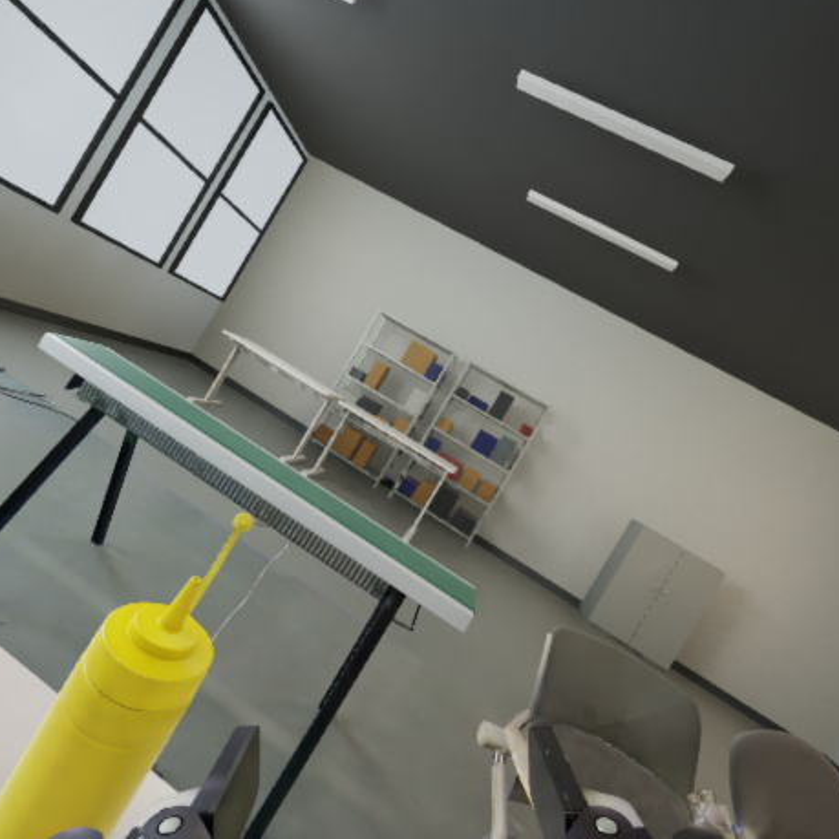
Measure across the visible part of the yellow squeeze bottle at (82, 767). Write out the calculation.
True size: about 6.0 cm
Edges: (32, 737), (133, 797)
Size in pixels = sqrt((133 - 32)^2 + (797 - 737)^2) = 117 px
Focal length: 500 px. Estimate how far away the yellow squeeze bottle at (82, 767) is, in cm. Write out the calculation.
Distance = focal length * true size / size in pixels = 500 * 6.0 / 117 = 25.6 cm
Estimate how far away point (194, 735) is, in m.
1.35
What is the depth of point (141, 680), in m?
0.24
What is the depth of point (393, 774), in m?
1.63
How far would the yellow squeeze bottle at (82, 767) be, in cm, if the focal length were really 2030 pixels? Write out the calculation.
Distance = focal length * true size / size in pixels = 2030 * 6.0 / 117 = 104.1 cm
